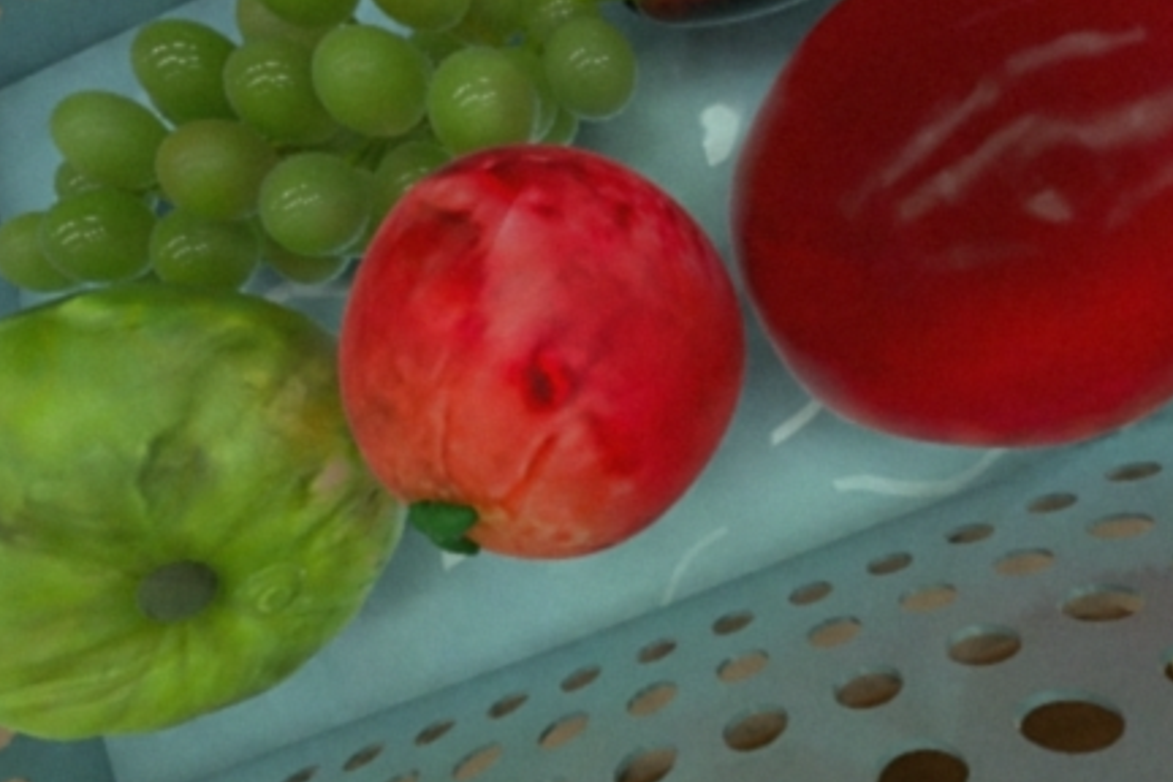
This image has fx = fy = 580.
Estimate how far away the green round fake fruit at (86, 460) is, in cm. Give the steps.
Real size ~ 6.5 cm
Opposite edges: (26, 306), (188, 721)
Apparent size = sqrt((188 - 26)**2 + (721 - 306)**2) = 445 px
Distance from the camera = focal length * real size / apparent size = 580 * 6.5 / 445 = 8.5 cm
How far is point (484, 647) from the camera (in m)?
0.13
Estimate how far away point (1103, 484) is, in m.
0.10
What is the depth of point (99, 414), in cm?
7.4
